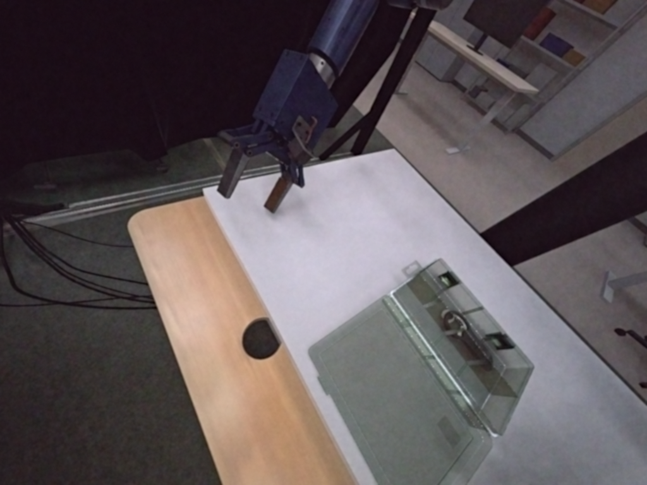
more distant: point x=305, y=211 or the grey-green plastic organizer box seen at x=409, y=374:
point x=305, y=211
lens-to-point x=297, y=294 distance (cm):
29.7
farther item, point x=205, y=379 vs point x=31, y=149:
point x=31, y=149
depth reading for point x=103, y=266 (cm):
82.5
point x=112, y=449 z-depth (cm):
60.4
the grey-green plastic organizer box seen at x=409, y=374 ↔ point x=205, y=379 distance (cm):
24.4
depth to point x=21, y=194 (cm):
86.6
